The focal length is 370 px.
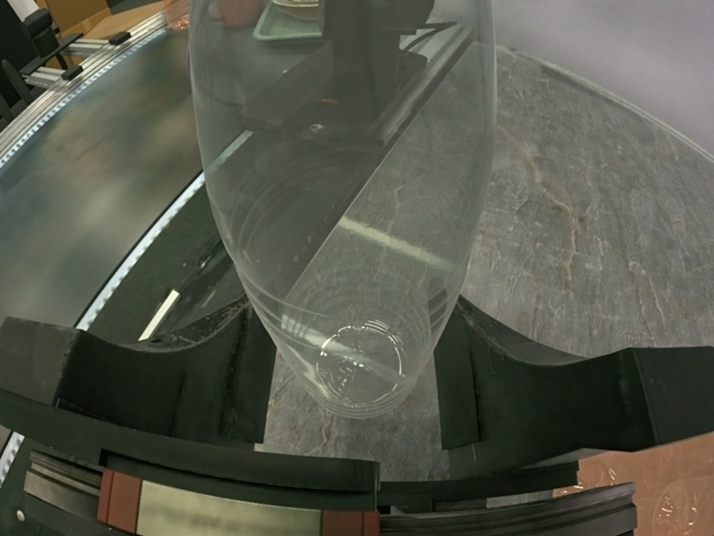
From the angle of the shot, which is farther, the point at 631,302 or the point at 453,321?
the point at 631,302

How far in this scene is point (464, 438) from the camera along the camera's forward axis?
3.82 inches

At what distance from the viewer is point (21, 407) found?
0.031m

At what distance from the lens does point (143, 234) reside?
0.272 meters

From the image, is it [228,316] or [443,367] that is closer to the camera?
[228,316]

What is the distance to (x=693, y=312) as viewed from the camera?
0.783 feet

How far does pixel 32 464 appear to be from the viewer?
0.107 ft

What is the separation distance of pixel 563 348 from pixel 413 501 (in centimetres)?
20.7

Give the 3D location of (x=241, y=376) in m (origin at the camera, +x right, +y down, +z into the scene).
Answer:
(-0.033, 0.031, 0.099)

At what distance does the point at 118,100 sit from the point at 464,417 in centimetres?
51.4

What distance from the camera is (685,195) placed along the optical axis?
12.30 inches

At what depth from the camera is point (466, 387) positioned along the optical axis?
3.97 inches

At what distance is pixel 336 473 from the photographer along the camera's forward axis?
1.17 inches

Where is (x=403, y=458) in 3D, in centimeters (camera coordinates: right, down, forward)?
(2.7, 11.0, 19.4)

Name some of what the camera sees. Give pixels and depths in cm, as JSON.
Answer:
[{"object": "clear bottle", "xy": [381, 124], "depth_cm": 4.1}]

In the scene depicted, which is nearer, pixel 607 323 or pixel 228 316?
pixel 228 316

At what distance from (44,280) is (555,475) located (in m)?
0.372
